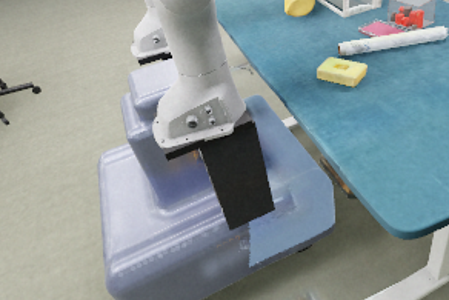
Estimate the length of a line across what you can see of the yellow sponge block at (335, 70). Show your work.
Real size ≈ 11.9 cm
Edge pixels: (318, 67), (364, 76)
Apparent size = √((364 − 318)² + (76 − 67)²) = 47 px
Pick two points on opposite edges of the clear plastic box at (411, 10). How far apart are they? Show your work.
Real size ≈ 14.1 cm
Edge pixels: (389, 5), (434, 16)
Apparent size = √((434 − 389)² + (16 − 5)²) = 46 px
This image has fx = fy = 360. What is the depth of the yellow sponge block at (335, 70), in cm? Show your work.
Distance = focal length × real size ÷ apparent size = 360 × 11.9 ÷ 47 = 91.1 cm
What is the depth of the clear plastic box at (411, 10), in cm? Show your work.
Distance = focal length × real size ÷ apparent size = 360 × 14.1 ÷ 46 = 110.3 cm
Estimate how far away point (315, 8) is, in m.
1.33
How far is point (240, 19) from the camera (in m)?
1.35
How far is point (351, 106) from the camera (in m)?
0.84
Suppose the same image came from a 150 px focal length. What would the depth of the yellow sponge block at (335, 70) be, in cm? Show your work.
Distance = focal length × real size ÷ apparent size = 150 × 11.9 ÷ 47 = 38.0 cm
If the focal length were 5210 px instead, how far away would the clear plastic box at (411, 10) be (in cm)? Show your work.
Distance = focal length × real size ÷ apparent size = 5210 × 14.1 ÷ 46 = 1597.0 cm
